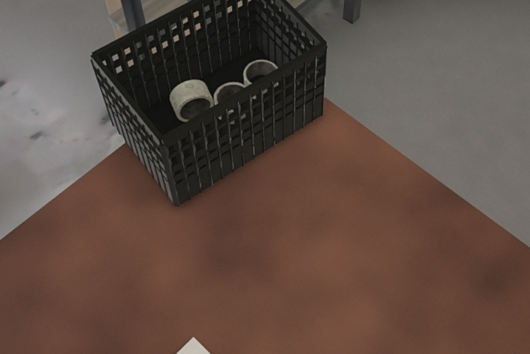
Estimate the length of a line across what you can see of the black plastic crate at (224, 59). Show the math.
True size ~ 50.5 cm
Opposite edges: (123, 137), (306, 21)
Apparent size = sqrt((306 - 123)**2 + (137 - 21)**2) = 217 px
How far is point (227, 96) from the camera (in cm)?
186.3
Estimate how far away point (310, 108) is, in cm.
178.0
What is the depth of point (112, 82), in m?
1.559
